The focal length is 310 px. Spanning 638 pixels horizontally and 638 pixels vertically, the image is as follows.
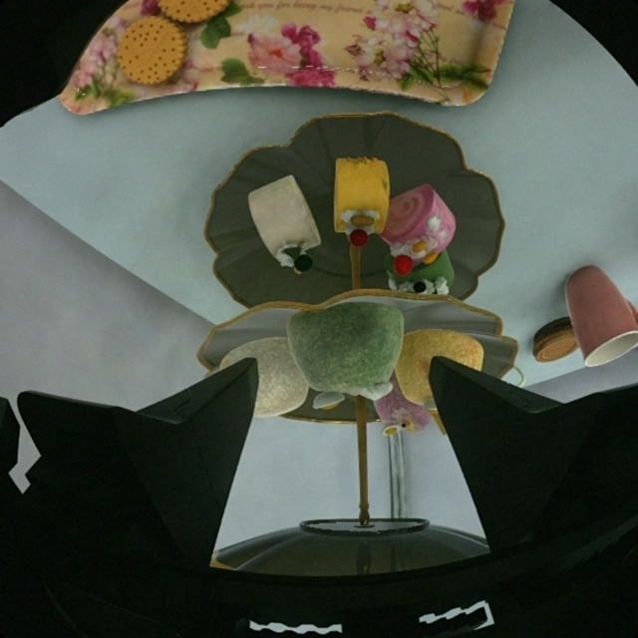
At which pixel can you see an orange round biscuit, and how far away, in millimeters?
[146, 55], 118 millimeters

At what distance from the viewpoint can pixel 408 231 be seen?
0.20m

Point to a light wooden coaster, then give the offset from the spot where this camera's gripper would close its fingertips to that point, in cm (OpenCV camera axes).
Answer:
(559, 347), offset (37.6, 2.6, 27.6)

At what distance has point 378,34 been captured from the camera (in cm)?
12.4

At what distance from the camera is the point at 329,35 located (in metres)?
0.13

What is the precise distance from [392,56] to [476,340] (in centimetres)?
17.8

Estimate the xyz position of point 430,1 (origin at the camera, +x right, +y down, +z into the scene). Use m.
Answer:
(0.064, -0.182, 0.100)

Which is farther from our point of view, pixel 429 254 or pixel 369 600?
pixel 429 254

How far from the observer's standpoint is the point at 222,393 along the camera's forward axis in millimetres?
76

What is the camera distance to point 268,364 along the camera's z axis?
0.528 feet

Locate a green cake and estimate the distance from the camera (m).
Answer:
(330, 355), 0.123 m

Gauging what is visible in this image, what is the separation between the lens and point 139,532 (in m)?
0.04

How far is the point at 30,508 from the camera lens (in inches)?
1.24

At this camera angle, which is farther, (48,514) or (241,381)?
(241,381)

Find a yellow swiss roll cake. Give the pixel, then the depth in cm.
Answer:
(351, 205), 18.6 cm

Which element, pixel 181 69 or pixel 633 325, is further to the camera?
pixel 633 325

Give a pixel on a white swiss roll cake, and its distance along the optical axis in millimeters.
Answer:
(296, 234), 202 millimeters

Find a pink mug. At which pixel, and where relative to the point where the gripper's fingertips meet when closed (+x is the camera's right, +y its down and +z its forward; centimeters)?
[600,338], offset (28.9, 0.1, 11.9)

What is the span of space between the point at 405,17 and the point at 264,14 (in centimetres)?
8.1

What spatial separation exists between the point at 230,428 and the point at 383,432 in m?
0.16

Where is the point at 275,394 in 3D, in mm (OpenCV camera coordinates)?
(-23, 40, 160)

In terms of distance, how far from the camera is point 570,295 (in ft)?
0.93

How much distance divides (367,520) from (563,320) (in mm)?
421
